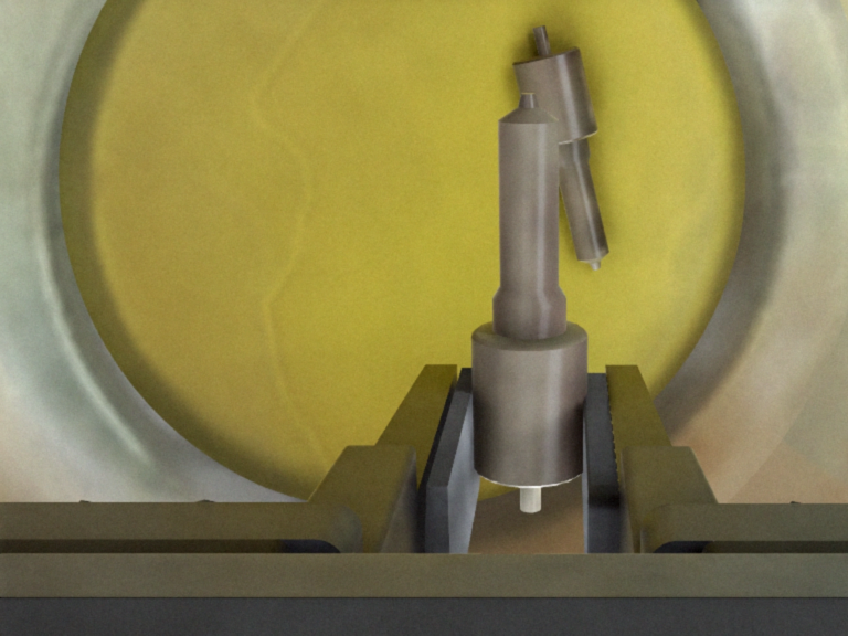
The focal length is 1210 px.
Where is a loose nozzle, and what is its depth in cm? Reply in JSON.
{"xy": [537, 433], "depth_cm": 14.0}
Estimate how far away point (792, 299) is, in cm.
25.4
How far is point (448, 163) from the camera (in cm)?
24.4
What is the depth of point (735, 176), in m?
0.256
